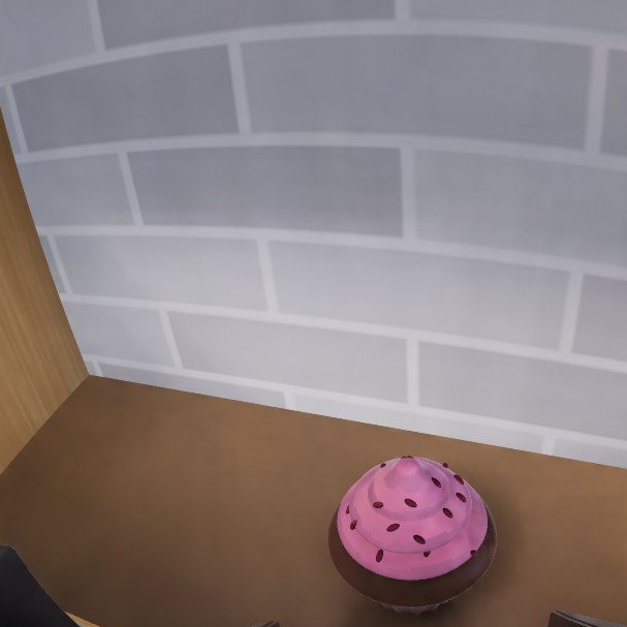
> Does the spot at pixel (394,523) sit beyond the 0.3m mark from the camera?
no
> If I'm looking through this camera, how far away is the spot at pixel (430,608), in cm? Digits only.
17.6
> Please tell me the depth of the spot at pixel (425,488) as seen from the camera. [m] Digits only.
0.160
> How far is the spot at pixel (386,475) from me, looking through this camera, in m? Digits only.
0.166
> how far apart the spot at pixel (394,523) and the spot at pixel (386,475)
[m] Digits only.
0.014
